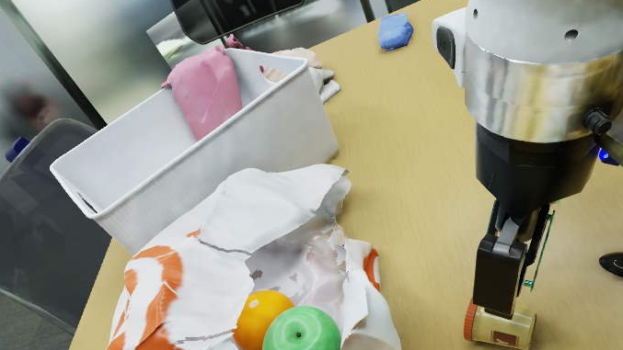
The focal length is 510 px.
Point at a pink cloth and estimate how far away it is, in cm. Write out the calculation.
Location: (213, 74)
Edge pixels: (181, 107), (235, 71)
Span in pixels = sqrt((235 - 181)^2 + (107 - 71)^2) = 65 px
Physical span ≈ 11.9 cm
Distance from the camera = focal length * physical span / span in pixels = 510 * 11.9 / 65 = 93.4 cm
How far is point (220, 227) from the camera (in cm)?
59.5
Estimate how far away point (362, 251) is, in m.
0.581
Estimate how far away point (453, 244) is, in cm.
59.9
